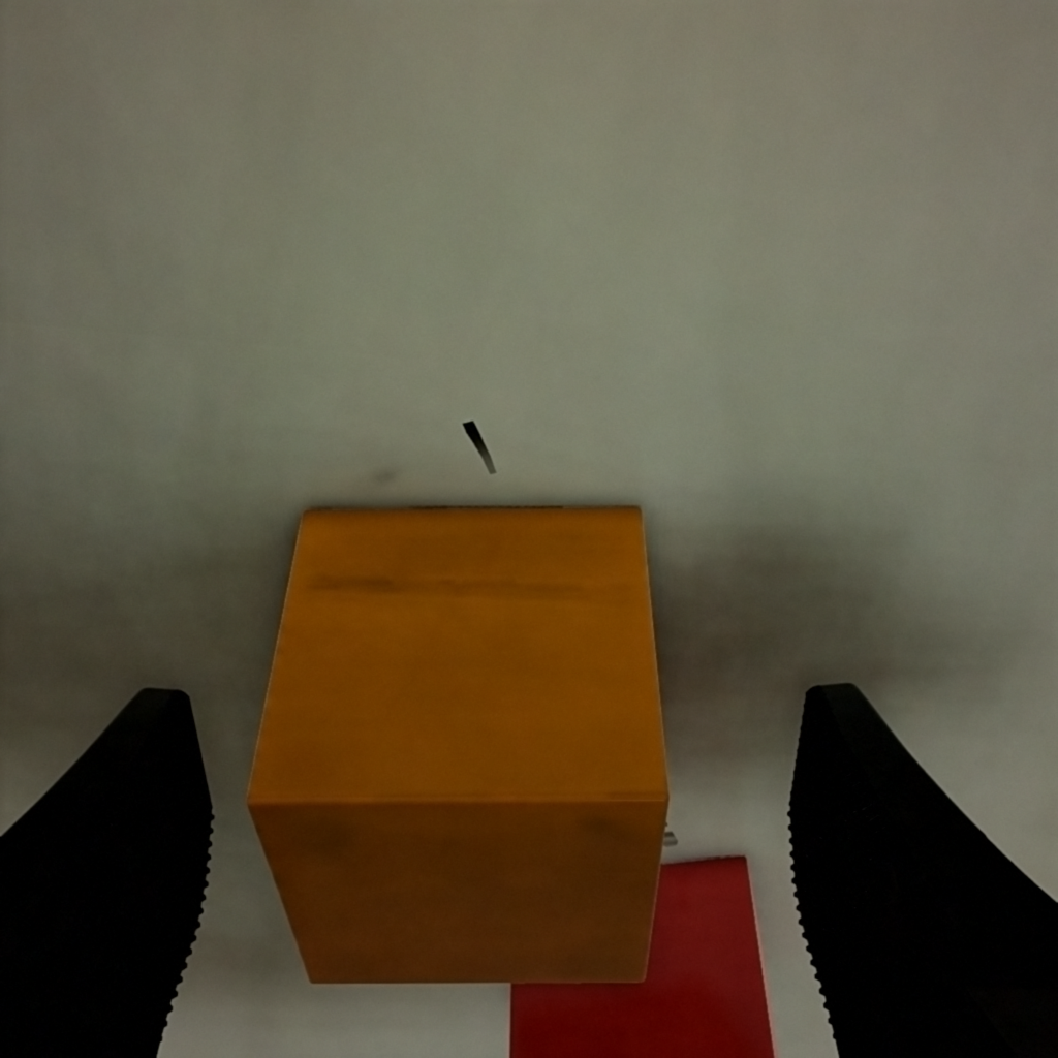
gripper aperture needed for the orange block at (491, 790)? 1.6 inches
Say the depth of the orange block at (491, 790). 4.4 inches
